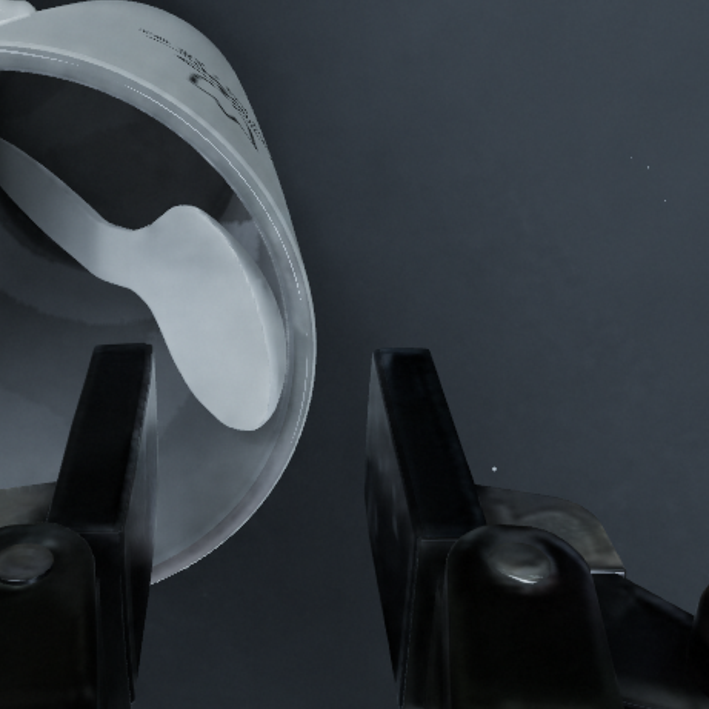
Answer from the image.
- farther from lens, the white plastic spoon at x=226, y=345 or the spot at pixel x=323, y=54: The spot at pixel x=323, y=54.
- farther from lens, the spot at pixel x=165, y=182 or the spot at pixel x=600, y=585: The spot at pixel x=165, y=182.
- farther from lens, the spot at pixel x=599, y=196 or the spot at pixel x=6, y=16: The spot at pixel x=599, y=196.
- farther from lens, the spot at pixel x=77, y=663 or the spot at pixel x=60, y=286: The spot at pixel x=60, y=286.
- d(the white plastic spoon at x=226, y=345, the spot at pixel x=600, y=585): 8.7 centimeters.
